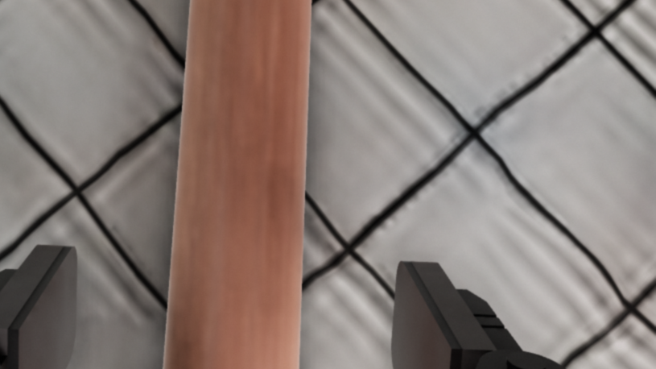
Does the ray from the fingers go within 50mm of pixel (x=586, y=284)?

no

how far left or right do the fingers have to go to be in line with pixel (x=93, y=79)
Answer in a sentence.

Compared with the fingertips, pixel (x=93, y=79) sits off to the side by 33mm left.

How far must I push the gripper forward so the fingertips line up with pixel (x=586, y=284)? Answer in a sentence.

The fingertips would draw even with pixel (x=586, y=284) after a forward move of 21mm.

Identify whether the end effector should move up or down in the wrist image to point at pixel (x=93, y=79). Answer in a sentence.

In image space, the end effector points at pixel (x=93, y=79) after moving up.

